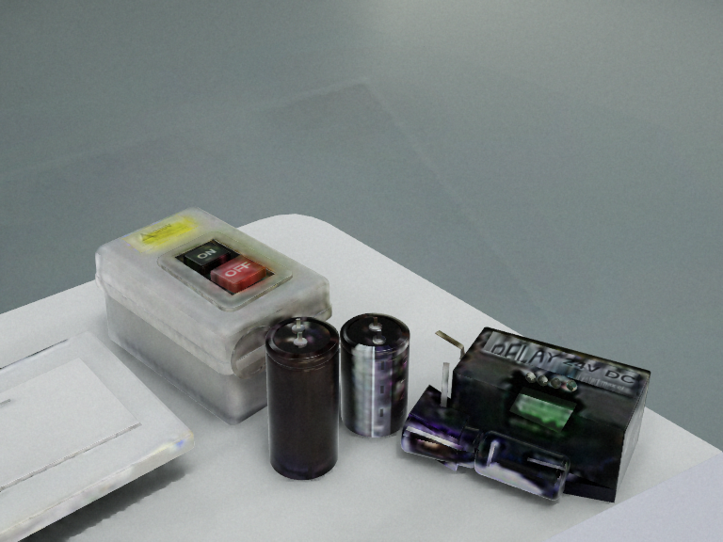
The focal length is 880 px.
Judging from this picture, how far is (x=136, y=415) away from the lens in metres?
0.344

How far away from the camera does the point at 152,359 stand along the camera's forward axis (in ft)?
1.320

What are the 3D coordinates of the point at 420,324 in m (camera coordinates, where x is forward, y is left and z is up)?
(0.438, -0.029, -0.027)

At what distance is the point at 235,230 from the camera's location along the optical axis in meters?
0.417

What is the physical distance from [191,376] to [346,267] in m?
0.131

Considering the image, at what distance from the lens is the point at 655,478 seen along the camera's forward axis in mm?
348

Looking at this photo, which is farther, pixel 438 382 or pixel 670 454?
pixel 438 382

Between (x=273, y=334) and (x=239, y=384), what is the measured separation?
0.044 metres

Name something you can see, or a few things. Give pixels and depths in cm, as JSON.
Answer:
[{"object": "dark capacitor", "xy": [366, 344], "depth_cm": 34.8}, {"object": "black module", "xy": [586, 410], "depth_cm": 32.6}, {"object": "grey switch box", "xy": [173, 314], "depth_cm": 36.8}]

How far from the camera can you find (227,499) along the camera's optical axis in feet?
1.111

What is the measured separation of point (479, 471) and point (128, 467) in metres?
0.133

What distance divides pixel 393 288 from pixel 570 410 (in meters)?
0.164

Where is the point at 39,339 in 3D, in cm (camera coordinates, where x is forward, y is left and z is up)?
(42.7, 15.7, -3.3)

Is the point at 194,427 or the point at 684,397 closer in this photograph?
the point at 194,427

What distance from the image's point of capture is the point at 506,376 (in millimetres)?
343

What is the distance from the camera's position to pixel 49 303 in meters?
0.454

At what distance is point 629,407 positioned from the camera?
1.073 ft

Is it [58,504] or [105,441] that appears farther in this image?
[105,441]
